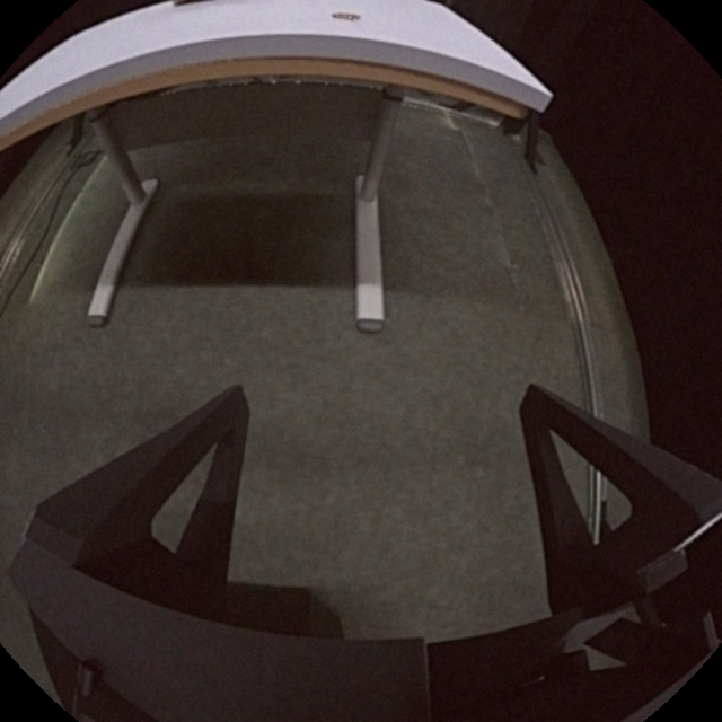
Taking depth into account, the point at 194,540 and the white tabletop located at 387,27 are 362 millimeters apart.
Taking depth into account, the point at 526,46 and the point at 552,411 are 1723 millimeters apart.
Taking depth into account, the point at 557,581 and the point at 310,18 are 393 millimeters apart.
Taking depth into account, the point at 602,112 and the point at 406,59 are 1285 millimeters apart.
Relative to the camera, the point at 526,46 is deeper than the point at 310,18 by 609 millimeters.
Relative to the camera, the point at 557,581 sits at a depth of 69 millimeters.
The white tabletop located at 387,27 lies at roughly 163 millimeters from the camera.
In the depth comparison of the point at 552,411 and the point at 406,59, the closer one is the point at 552,411.
